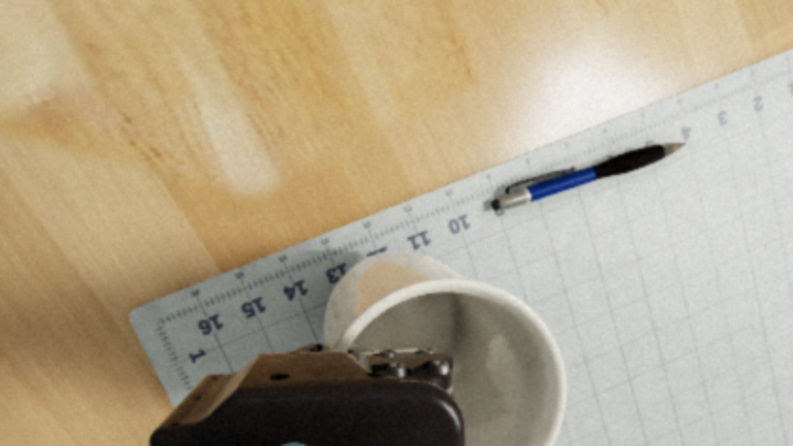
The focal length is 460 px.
The scene depth at the pen at (530, 194) is 26.2 cm.
With the gripper as reference, the pen at (530, 194) sits to the right.
In the wrist view, the vertical jog that puts the tool tip in line with the pen at (530, 194) is 6.7 cm up.
